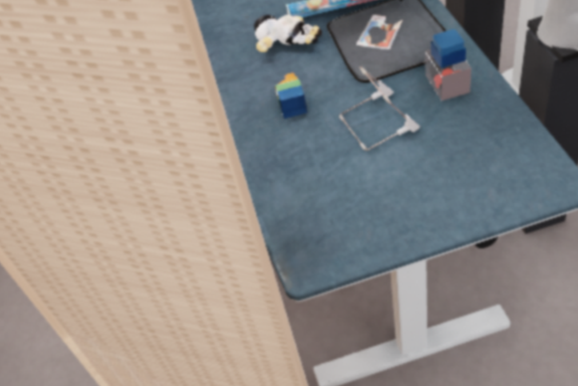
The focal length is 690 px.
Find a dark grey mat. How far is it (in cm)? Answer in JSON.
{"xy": [422, 32], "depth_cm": 187.0}
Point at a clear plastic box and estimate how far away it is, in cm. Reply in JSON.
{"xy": [454, 80], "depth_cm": 165.9}
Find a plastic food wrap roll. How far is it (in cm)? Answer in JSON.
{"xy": [335, 4], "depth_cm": 199.1}
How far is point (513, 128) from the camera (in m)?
1.60
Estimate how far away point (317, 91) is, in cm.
180.1
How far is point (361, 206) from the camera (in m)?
1.52
